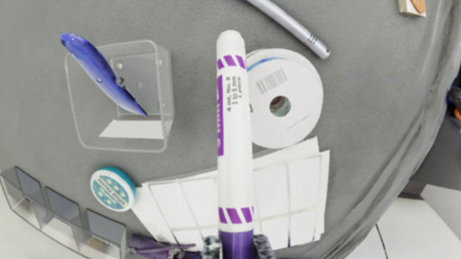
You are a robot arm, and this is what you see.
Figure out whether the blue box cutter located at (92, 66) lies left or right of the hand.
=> Left.
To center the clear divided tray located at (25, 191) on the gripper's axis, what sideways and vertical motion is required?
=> Left 38.5 centimetres, then down 9.8 centimetres.
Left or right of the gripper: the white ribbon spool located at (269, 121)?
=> Right.
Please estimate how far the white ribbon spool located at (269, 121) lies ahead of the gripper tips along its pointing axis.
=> 10.8 centimetres.
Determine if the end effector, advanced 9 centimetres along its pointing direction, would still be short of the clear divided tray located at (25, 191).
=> Yep.
